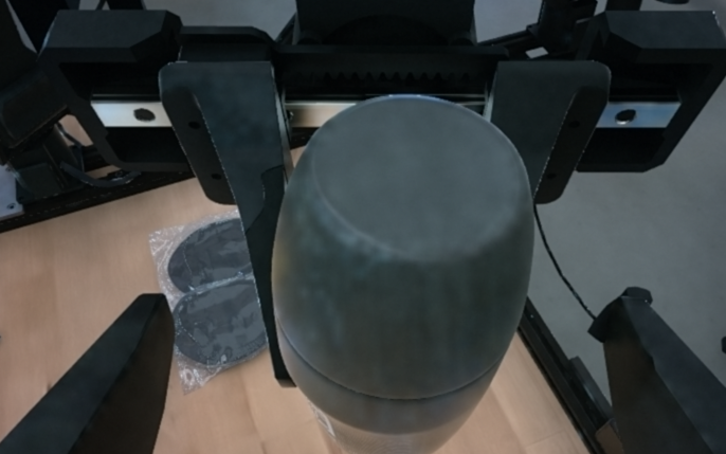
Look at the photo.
the grey toiletry bottle at (374,257) or point (703,237) farther away - Point (703,237)
point (216,140)-to-point (252,453) depth gap - 0.32 m
point (500,330) distance to camera - 0.09 m
spatial distance point (216,140) to the grey toiletry bottle at (374,257) - 0.09 m
point (634,155) observed depth - 0.19 m
point (483,277) distance from point (252,453) - 0.44 m
sensor-to-point (483,277) distance - 0.08 m
